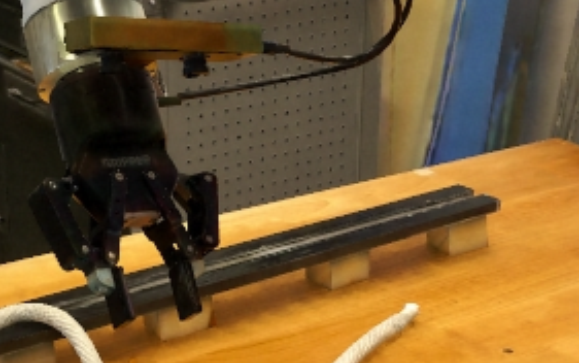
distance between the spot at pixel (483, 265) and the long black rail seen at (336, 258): 0.20 m
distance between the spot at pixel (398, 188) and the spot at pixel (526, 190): 0.16 m
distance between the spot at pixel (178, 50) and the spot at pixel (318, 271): 0.57 m
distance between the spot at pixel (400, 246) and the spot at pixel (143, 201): 0.65 m
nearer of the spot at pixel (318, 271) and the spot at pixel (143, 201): The spot at pixel (143, 201)
